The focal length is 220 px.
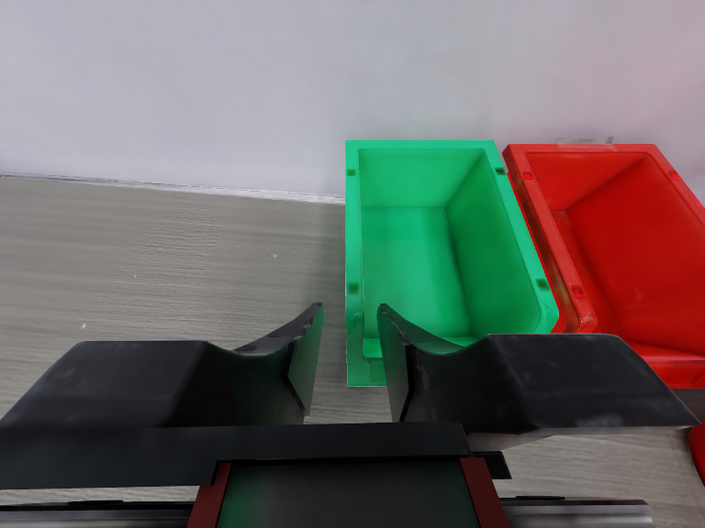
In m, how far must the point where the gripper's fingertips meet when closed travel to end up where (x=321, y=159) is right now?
0.17

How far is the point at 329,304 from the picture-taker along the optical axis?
0.661 ft

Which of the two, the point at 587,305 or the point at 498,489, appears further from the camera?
the point at 498,489

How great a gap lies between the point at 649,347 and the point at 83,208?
541 millimetres

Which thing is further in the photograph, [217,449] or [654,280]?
[654,280]

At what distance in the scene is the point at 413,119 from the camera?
0.19 metres

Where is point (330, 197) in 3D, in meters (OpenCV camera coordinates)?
(-0.028, -0.088, 0.287)

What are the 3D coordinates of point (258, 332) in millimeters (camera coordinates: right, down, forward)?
(-83, 60, 191)

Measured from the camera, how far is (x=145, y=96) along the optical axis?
18.7 centimetres

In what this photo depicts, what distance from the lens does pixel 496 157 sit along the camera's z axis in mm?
168

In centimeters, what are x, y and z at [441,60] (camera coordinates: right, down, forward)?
(6.1, -14.0, 15.0)

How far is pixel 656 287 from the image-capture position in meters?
0.17

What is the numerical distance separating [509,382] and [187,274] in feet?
0.84

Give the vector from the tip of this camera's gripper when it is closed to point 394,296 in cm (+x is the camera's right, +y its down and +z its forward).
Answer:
(4.0, 0.7, 5.9)

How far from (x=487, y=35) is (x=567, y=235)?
0.668ft

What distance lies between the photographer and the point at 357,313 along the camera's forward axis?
0.400 feet

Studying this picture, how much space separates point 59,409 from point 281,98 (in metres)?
0.22

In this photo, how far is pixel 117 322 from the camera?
194 millimetres

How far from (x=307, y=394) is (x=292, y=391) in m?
0.02

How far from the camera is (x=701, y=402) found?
6.84 inches

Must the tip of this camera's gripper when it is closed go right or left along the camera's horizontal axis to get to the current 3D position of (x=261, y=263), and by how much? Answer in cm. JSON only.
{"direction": "left", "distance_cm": 8.9}

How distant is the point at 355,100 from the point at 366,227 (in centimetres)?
11.0

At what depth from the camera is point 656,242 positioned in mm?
168

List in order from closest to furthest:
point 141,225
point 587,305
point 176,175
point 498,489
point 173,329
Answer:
point 587,305 → point 498,489 → point 173,329 → point 141,225 → point 176,175

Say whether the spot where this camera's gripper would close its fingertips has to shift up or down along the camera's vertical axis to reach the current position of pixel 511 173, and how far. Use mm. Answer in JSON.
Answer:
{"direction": "up", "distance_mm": 94}

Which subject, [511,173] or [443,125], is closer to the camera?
[511,173]

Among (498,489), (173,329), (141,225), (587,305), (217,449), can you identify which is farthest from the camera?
(141,225)
